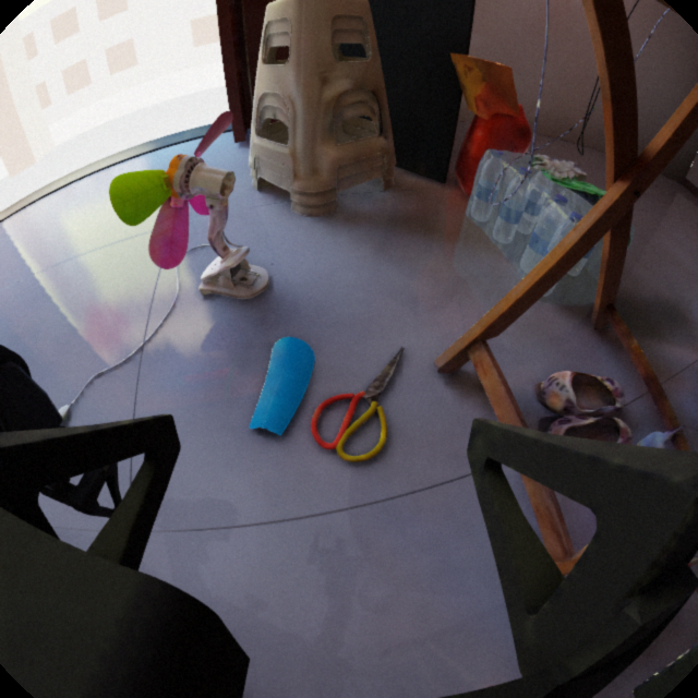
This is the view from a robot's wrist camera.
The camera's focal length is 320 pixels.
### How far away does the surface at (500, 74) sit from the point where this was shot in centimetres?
47.5

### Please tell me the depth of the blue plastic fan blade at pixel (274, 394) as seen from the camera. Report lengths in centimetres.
45.9

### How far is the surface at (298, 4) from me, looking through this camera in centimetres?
38.4

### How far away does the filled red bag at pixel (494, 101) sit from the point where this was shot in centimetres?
54.3

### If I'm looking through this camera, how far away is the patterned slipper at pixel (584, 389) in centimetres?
47.2

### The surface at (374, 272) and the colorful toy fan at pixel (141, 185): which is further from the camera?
surface at (374, 272)

